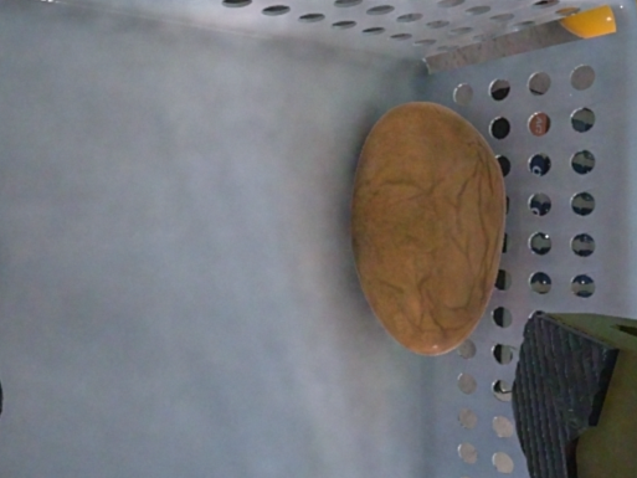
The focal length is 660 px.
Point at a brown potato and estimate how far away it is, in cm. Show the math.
Location: (405, 214)
Edge pixels: (427, 102), (427, 355)
Span in pixels = 355 - 102 = 253 px
Real span ≈ 8.9 cm
Depth = focal length · real span / span in pixels = 660 · 8.9 / 253 = 23.2 cm
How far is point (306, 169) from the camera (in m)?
0.236
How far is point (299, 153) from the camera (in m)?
0.233
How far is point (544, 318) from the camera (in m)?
0.068
